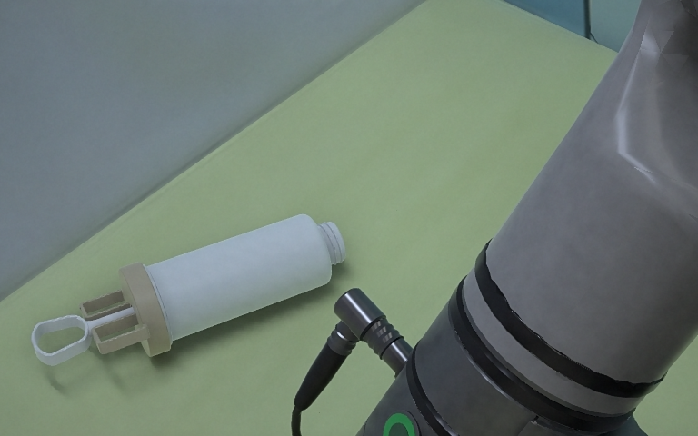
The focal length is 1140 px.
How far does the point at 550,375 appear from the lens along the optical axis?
0.929ft

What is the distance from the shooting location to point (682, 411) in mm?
583

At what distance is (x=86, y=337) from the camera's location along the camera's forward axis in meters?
0.601

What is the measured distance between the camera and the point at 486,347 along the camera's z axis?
29.1 cm

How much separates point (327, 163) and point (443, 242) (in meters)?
0.102

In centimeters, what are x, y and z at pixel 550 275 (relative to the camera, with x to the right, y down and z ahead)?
(4.9, 1.4, 27.7)

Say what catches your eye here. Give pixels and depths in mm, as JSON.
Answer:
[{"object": "white cylinder", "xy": [257, 259], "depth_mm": 620}]

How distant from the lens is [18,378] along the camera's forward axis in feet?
2.054

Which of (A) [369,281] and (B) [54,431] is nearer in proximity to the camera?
(B) [54,431]

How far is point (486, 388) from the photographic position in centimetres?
29.1

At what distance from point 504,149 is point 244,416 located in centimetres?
25.0

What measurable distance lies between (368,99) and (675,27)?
505 millimetres

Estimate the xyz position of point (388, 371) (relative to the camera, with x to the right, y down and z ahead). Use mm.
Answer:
(21, 82, 613)

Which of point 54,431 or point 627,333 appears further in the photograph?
point 54,431

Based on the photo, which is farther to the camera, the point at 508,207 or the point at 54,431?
the point at 508,207

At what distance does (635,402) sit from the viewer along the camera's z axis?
11.63 inches

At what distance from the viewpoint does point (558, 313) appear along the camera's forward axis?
27.7 cm

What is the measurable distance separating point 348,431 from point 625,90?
35.2 cm
